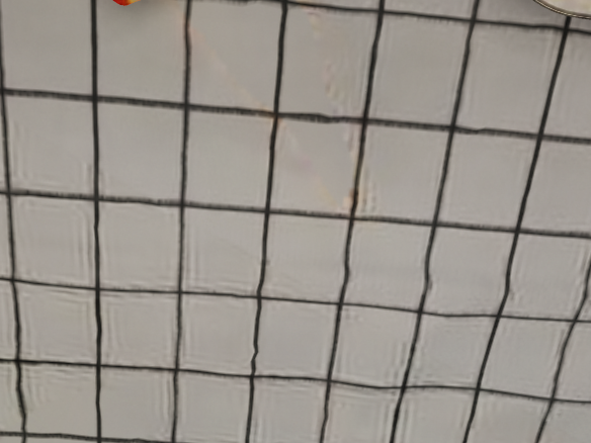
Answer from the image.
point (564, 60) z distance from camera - 39.1cm
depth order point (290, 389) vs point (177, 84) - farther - point (290, 389)
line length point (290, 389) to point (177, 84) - 16.8cm
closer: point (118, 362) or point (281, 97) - point (281, 97)
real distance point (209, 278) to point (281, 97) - 9.7cm
